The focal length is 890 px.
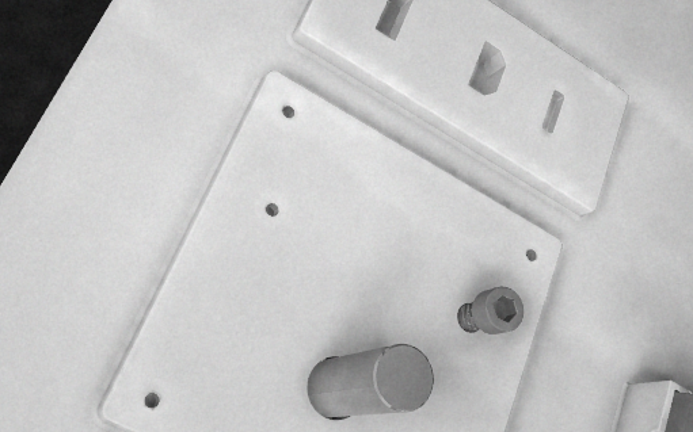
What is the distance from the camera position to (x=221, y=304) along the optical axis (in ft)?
0.78

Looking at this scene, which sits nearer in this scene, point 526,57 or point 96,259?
point 96,259

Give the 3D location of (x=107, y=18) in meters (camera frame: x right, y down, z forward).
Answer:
(-0.068, -0.056, 0.252)

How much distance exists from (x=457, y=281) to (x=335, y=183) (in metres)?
0.05

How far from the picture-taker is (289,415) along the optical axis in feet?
0.78

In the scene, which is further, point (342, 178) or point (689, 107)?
point (689, 107)

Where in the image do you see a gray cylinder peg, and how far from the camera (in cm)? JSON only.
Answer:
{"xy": [398, 370], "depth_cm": 20.9}

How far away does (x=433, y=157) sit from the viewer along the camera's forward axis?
28.6 centimetres

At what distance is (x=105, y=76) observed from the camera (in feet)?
0.81

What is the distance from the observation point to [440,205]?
0.895 ft

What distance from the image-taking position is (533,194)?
299 millimetres

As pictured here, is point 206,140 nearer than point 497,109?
Yes

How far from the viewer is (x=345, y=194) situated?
26.0 centimetres

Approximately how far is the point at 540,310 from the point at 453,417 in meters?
0.05

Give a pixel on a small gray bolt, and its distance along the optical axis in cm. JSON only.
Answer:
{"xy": [495, 312], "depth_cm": 25.0}

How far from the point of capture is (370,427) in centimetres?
24.7

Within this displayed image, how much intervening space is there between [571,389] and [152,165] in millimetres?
151

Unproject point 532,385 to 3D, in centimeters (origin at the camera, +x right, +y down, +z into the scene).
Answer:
(5.9, 5.4, 28.1)

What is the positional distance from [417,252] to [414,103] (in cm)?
4.8
